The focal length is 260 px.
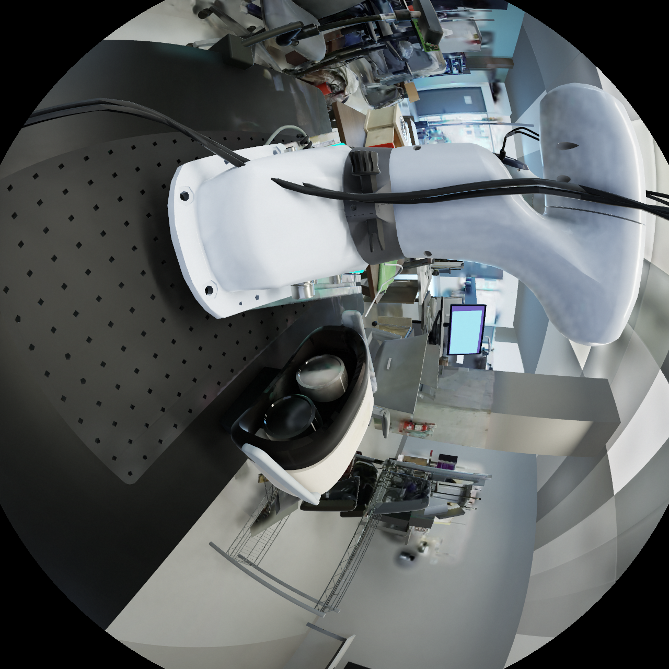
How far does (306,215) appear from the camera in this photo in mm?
171

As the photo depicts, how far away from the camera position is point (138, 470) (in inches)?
7.13

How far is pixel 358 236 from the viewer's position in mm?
192

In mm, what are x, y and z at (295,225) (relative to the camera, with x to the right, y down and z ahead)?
(-28, -78, 170)

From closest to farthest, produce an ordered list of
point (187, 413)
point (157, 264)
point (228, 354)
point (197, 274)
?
point (197, 274), point (157, 264), point (187, 413), point (228, 354)

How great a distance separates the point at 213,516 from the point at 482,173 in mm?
1591

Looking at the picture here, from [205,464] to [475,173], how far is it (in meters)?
0.411

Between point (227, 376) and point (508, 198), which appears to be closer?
point (508, 198)

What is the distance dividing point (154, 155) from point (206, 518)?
1.481m

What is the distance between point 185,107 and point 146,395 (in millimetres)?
326

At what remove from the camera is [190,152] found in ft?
0.662

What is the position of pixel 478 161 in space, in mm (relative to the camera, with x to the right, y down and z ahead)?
(105, -127, 139)

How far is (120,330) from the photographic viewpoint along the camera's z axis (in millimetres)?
173

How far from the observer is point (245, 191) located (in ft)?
0.493

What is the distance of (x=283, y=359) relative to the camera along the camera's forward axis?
0.410 m

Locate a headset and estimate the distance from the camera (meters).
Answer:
[284,425], 0.221 meters

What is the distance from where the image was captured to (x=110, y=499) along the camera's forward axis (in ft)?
0.502

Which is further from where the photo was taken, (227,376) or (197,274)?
(227,376)
